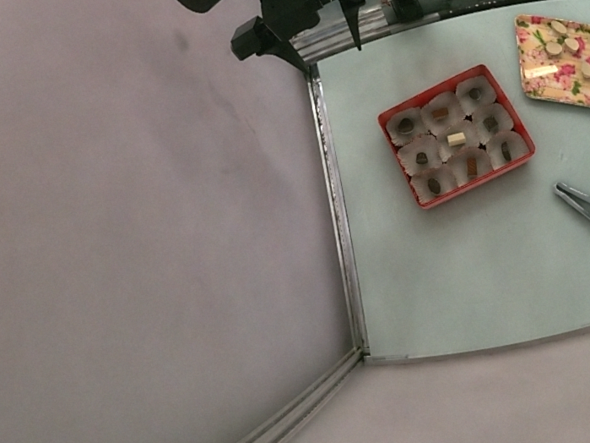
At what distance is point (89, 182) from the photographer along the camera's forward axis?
24.4cm

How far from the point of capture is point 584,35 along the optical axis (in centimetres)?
39.9

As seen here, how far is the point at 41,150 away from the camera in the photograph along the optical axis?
0.204m

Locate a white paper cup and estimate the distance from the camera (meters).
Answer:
(396,139), 0.614 meters

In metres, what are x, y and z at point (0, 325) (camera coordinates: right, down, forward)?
(-0.211, 0.072, 0.149)

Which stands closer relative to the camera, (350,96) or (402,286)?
(402,286)

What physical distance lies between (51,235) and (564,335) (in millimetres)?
788

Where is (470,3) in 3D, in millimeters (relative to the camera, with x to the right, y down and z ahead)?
(396, -508, 534)

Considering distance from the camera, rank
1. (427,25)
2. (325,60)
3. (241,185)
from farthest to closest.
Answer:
(325,60)
(427,25)
(241,185)

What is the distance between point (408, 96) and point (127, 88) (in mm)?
541

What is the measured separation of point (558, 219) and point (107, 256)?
2.266 feet

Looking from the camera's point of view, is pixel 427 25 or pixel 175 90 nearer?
pixel 175 90

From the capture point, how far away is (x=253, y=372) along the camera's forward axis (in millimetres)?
380

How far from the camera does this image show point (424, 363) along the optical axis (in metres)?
0.570

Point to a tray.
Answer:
[565, 84]

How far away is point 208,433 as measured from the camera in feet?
0.939

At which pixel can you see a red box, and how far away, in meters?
[466,75], 0.511 meters

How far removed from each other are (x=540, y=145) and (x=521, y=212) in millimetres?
141

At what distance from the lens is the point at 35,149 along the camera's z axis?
0.651ft

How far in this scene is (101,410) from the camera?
0.199 metres
